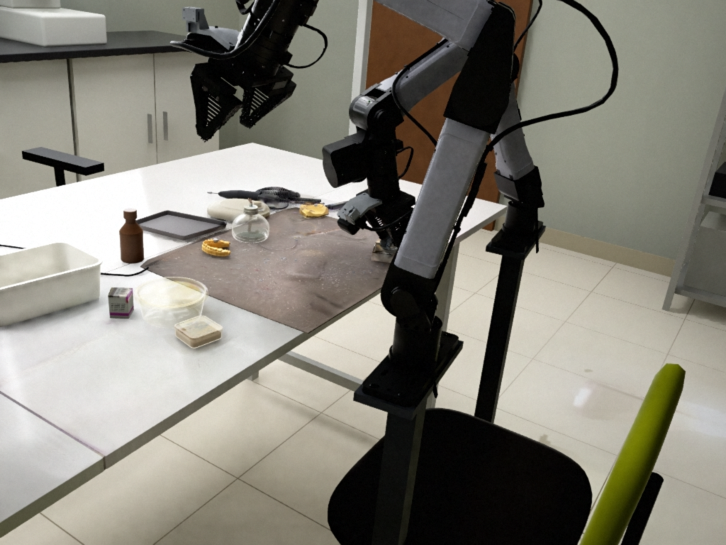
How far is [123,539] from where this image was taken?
1.65m

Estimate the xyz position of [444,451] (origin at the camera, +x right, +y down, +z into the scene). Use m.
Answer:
(0.152, 0.336, 1.305)

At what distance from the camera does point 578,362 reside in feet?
8.58

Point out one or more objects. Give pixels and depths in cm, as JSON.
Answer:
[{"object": "brown bottle", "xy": [135, 241], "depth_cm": 120.3}, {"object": "white container", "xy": [68, 276], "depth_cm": 102.8}, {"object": "dark tray", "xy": [196, 226], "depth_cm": 139.9}]

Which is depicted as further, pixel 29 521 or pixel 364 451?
pixel 364 451

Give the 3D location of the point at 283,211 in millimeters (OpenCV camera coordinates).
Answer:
(-175, -136, 1540)

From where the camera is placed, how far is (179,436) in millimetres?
2013

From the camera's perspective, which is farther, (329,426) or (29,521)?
(329,426)

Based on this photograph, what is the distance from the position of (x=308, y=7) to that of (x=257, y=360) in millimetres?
464

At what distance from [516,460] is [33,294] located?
878 millimetres

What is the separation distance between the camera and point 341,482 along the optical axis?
121.7cm

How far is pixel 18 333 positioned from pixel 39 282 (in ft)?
0.25

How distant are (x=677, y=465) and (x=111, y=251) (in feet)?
5.71

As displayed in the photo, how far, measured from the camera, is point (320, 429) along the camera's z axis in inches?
82.71

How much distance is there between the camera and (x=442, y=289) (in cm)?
181.1

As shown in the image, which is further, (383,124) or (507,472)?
(507,472)

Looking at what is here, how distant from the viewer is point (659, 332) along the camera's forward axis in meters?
2.91

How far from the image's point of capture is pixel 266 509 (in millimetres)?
1775
